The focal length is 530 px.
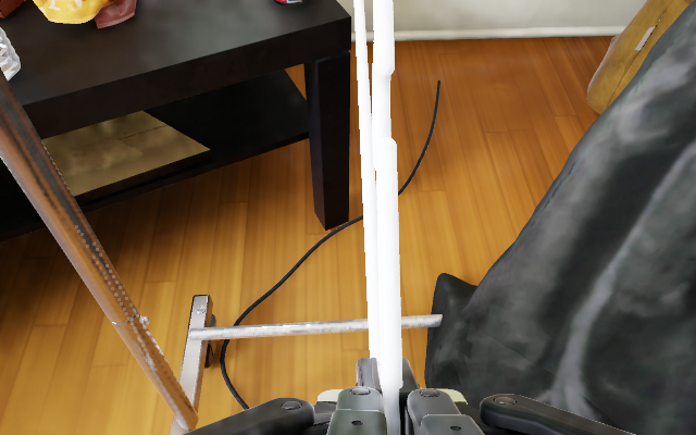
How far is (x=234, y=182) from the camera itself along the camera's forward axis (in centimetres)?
109.4

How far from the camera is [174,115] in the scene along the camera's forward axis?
3.002 feet

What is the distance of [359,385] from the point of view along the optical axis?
15.9cm

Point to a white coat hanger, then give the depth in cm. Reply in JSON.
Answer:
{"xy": [382, 158], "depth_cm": 16.7}

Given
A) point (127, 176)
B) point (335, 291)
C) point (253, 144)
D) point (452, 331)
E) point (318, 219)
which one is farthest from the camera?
point (318, 219)

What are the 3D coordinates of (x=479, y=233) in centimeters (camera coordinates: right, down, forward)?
(25.1, 3.0, 102.3)

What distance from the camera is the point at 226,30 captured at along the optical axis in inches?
26.07

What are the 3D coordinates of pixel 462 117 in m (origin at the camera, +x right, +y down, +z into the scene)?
(0.263, -0.228, 1.224)

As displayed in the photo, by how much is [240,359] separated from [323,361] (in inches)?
5.24

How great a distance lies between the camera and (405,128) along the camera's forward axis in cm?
119.9

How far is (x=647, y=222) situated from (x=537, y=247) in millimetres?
122

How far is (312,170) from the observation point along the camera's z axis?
929mm

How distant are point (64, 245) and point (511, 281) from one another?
0.46 meters

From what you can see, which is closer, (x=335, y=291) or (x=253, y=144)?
(x=253, y=144)

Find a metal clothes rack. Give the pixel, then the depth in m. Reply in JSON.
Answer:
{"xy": [73, 240], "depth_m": 0.374}

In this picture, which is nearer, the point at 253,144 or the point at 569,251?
the point at 569,251

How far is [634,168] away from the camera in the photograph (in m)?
0.45

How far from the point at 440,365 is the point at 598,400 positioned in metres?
0.23

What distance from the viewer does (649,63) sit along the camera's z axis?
438 mm
